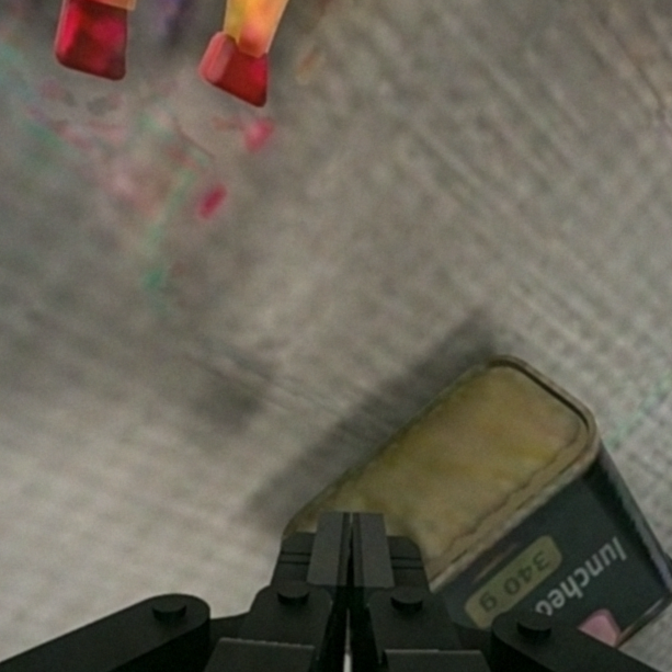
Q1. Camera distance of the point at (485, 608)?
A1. 185 mm

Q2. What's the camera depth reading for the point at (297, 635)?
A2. 100 mm

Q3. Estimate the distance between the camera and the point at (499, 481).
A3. 183 mm

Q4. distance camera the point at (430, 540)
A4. 182 mm

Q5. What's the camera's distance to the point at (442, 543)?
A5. 179 mm

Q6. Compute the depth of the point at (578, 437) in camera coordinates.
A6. 178 mm

